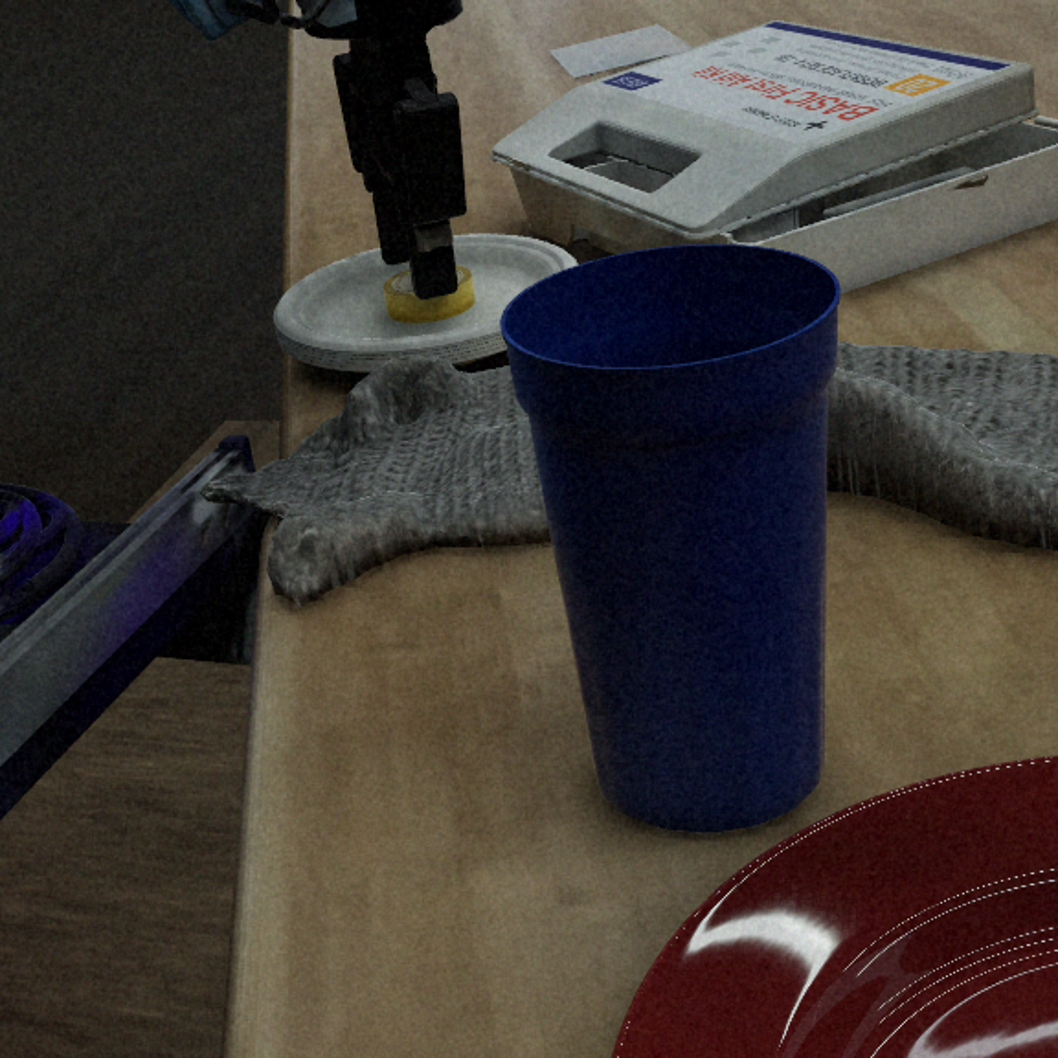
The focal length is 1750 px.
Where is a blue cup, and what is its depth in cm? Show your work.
Pixel: (634, 351)
Endpoints: (652, 824), (672, 246)
Apparent span = √((672 − 652)² + (824 − 246)²) = 578 px
True span ≈ 16.4 cm
Distance = focal length × true span ÷ apparent span = 1750 × 16.4 ÷ 578 = 49.7 cm
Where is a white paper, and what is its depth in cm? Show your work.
Pixel: (579, 67)
Endpoints: (562, 64), (676, 36)
Apparent span = √((676 − 562)² + (64 − 36)²) = 117 px
True span ≈ 9.6 cm
Distance = focal length × true span ÷ apparent span = 1750 × 9.6 ÷ 117 = 143.6 cm
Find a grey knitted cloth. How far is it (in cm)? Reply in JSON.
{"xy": [1018, 480], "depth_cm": 60.1}
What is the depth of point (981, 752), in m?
0.511
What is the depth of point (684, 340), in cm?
50.3
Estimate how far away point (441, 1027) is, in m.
0.447
